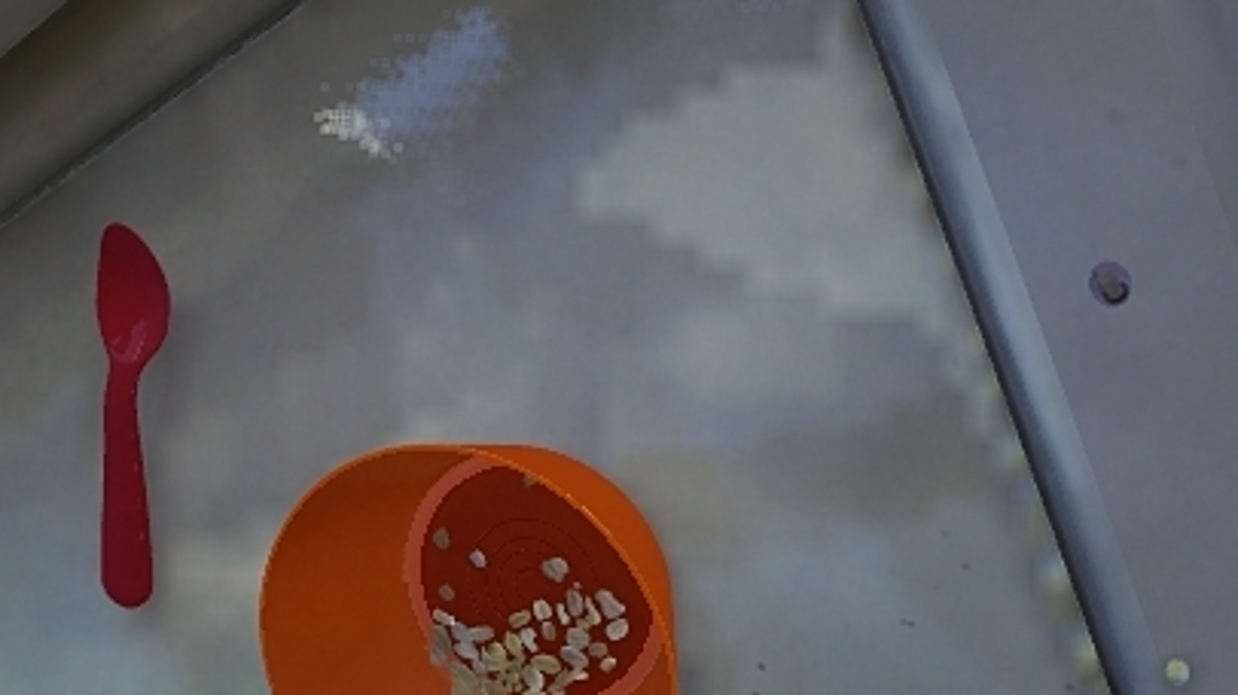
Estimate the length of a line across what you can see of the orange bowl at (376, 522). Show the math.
Actual size ≈ 11.8 cm
Edges: (265, 662), (676, 662)
Apparent size = 676 - 265 = 411 px
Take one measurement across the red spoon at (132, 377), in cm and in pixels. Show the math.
Actual size ≈ 14.7 cm
Edges: (132, 232), (132, 609)
Apparent size = 609 - 232 = 377 px
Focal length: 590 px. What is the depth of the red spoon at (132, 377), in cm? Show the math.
Depth = focal length * actual size / apparent size = 590 * 14.7 / 377 = 23.0 cm
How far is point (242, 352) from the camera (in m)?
0.217
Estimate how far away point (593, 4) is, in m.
0.171
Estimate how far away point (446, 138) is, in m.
0.187
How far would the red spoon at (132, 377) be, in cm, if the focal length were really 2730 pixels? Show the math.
Depth = focal length * actual size / apparent size = 2730 * 14.7 / 377 = 106.4 cm
